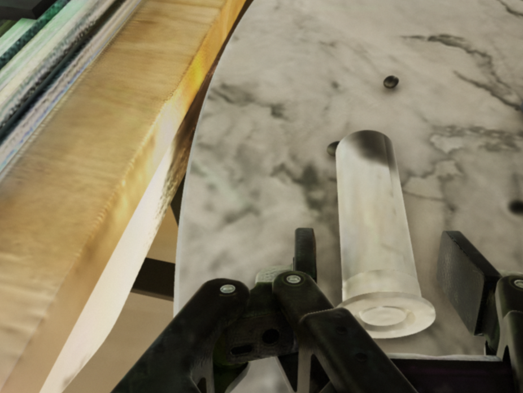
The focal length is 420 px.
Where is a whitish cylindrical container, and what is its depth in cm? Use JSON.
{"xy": [378, 268], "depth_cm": 14.4}
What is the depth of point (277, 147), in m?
0.220
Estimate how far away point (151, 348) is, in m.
0.092
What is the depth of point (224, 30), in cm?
37.6
